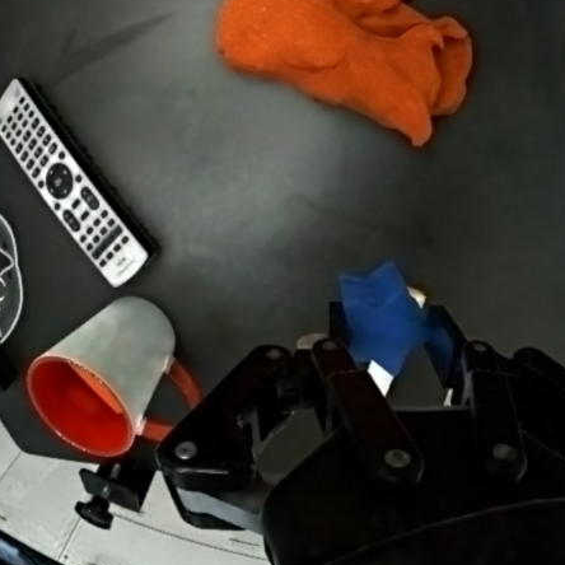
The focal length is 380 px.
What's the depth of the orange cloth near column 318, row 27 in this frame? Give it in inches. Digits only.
7.3
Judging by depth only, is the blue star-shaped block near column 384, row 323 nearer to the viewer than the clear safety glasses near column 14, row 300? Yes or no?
Yes.
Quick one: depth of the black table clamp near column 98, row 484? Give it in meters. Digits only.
0.373
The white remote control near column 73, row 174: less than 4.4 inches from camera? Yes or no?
No.
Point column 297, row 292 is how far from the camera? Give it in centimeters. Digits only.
29.3
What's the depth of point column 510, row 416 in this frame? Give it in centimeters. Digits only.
7.8
